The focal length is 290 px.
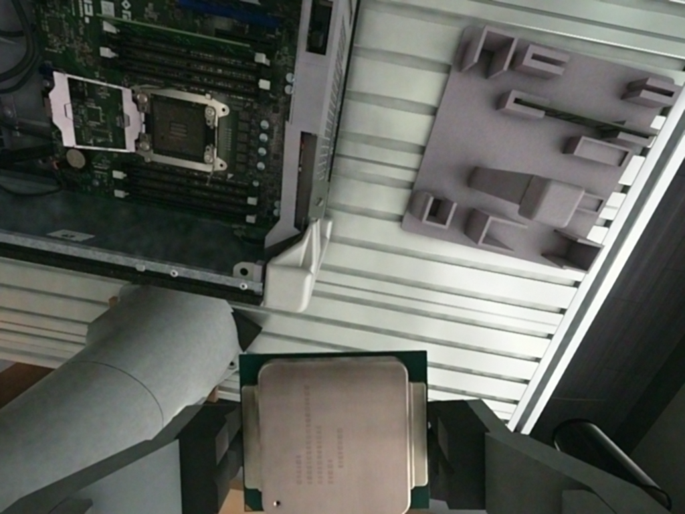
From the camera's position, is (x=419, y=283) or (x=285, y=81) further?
(x=419, y=283)

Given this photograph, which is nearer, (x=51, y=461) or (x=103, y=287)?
(x=51, y=461)

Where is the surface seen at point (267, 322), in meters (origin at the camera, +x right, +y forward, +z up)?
(-0.106, 0.414, -0.092)

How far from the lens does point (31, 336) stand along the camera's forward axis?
0.45m

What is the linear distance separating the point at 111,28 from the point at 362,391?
38.1 cm

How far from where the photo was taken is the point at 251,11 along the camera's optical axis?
260mm

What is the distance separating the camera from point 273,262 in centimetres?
19.8

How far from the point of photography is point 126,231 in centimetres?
26.6

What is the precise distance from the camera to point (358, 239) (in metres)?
0.36

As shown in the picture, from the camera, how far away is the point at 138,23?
0.25 m

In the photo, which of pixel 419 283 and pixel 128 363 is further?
pixel 419 283

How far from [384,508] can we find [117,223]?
12.63 inches

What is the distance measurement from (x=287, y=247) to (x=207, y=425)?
145 millimetres

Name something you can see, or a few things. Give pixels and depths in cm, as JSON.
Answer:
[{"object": "cpu", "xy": [348, 418], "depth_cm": 7.8}, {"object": "memory module", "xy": [560, 114], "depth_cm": 28.4}, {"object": "parts holder tray", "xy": [488, 154], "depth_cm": 31.8}]

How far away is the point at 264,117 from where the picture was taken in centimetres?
30.5

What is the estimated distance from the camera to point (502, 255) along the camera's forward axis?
362 millimetres

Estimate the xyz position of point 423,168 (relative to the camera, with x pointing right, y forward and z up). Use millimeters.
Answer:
(90, 326, 99)

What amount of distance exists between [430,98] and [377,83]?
0.06 metres
